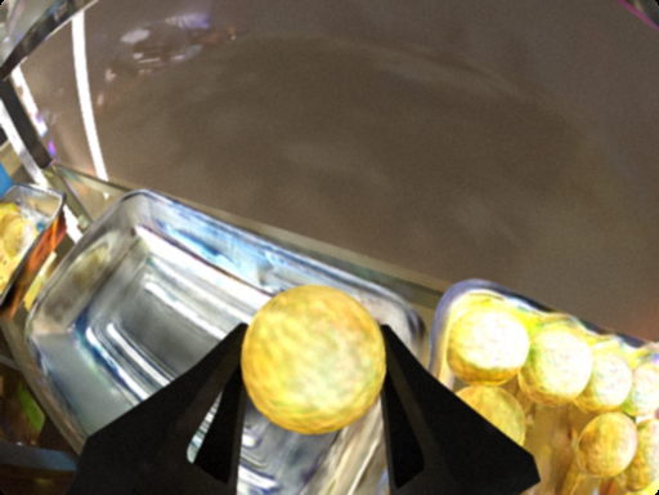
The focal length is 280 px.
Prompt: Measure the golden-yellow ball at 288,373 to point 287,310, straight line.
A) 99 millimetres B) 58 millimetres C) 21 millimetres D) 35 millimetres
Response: C

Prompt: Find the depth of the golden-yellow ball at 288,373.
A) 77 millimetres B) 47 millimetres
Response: A

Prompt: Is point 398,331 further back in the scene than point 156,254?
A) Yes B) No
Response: B

